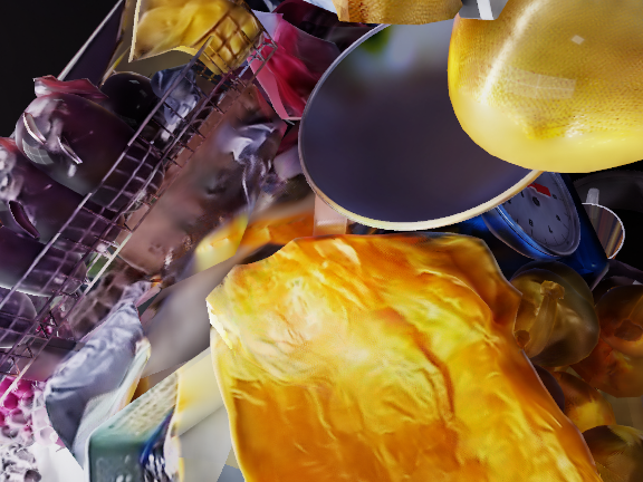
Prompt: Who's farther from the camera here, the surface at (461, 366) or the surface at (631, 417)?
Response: surface at (631, 417)

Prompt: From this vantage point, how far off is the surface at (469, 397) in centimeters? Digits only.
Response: 50.4

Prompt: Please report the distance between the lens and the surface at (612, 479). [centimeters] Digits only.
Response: 45.8

